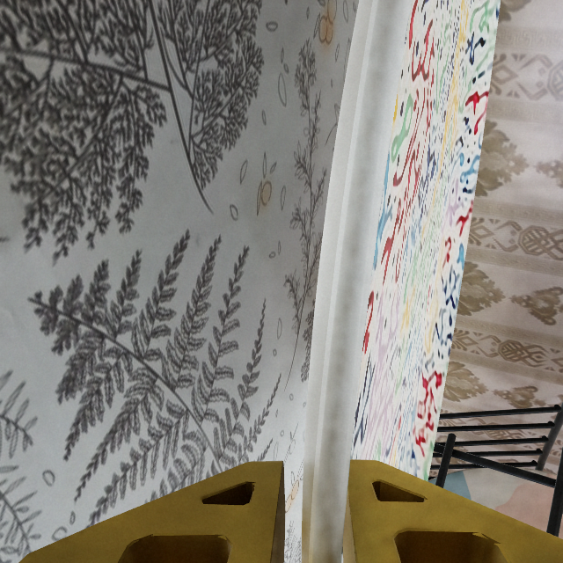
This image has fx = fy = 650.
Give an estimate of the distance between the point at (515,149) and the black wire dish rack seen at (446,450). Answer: about 258 millimetres
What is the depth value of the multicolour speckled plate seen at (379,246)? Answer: about 118 millimetres
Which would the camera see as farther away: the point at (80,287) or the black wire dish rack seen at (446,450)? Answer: the black wire dish rack seen at (446,450)
